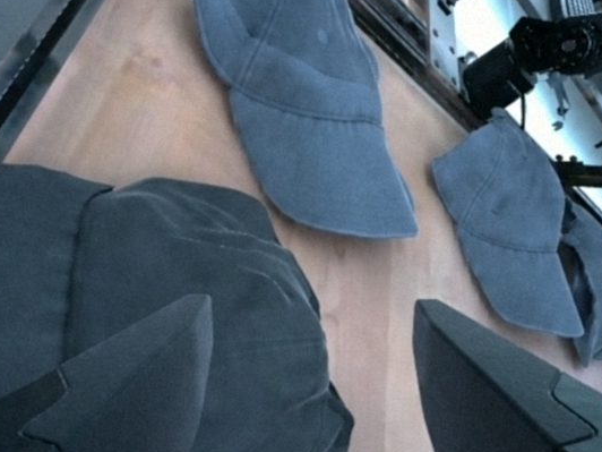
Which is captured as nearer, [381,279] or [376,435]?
[376,435]

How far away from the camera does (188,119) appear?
1.096 ft

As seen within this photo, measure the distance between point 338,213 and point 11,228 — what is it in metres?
0.20

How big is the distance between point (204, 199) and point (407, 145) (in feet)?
0.93

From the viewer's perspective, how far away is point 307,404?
0.794ft

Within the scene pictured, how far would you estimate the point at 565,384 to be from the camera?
0.220 ft

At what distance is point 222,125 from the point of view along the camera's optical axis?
1.157 ft

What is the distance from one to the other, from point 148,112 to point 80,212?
0.11 meters

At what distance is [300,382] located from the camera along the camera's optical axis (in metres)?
0.23

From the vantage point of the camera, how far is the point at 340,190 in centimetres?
35.5

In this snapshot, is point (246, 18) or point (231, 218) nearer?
point (231, 218)

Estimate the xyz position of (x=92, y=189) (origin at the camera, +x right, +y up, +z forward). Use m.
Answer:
(-0.088, 0.015, 0.241)

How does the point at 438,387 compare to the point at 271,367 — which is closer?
the point at 438,387

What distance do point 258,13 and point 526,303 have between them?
1.068 ft

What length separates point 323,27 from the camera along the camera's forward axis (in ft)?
1.20

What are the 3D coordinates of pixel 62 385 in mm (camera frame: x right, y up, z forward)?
(-28, -18, 67)

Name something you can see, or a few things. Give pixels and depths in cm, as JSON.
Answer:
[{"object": "blue grey hat", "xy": [308, 56], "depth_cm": 34.8}]

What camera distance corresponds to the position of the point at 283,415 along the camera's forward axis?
219 millimetres
